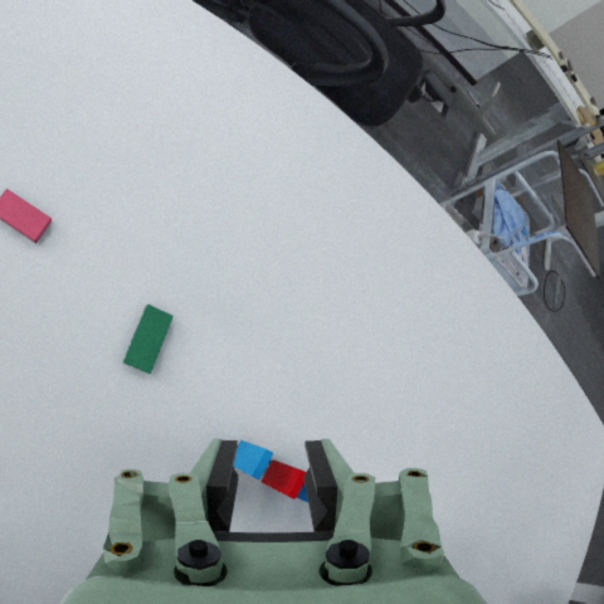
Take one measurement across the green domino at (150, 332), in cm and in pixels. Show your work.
Physical span ≈ 4.4 cm
Endpoints: (136, 368), (160, 309)
Span in the image = √((160 − 136)² + (368 − 309)²) = 64 px
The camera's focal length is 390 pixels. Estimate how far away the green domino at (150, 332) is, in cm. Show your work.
Depth = focal length × physical span ÷ span in the image = 390 × 4.4 ÷ 64 = 26.8 cm
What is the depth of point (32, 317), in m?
0.232
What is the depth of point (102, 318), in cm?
25.4
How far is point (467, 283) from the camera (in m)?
0.435
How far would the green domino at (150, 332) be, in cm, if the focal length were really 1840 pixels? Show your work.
Depth = focal length × physical span ÷ span in the image = 1840 × 4.4 ÷ 64 = 126.5 cm
